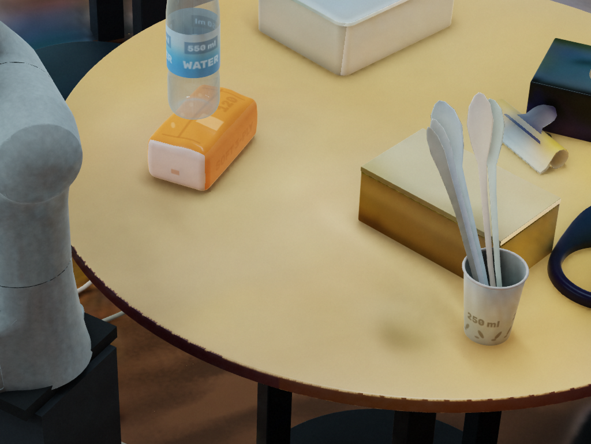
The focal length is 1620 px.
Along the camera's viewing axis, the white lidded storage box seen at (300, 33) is 2.46 m out.
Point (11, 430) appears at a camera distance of 1.85 m.
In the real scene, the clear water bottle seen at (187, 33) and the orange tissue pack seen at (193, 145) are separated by 0.21 m, point to point.
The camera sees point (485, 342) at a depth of 1.95 m.
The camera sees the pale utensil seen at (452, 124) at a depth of 1.93 m.
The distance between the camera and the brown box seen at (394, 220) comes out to 2.10 m.
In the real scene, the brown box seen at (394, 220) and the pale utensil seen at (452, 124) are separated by 0.21 m, point to point.
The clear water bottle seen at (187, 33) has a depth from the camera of 1.98 m.
